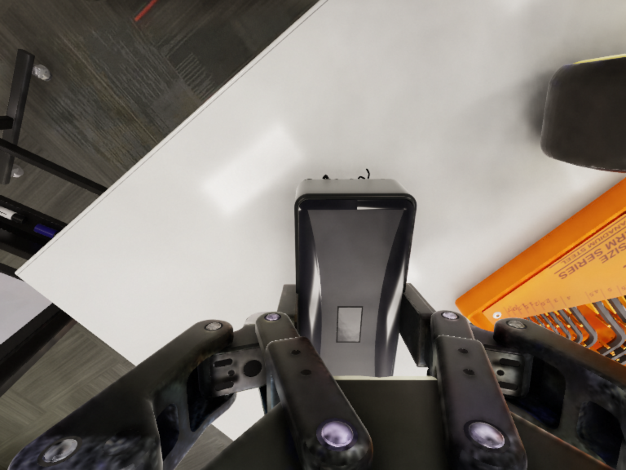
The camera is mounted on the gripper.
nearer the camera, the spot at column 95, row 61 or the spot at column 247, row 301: the spot at column 247, row 301
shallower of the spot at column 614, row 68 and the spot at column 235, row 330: the spot at column 614, row 68
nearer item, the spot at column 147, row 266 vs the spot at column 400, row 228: the spot at column 400, row 228
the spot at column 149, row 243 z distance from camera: 18.5 centimetres
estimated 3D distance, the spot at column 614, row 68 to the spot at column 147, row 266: 23.3 centimetres
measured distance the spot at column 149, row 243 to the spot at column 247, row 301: 6.8 centimetres
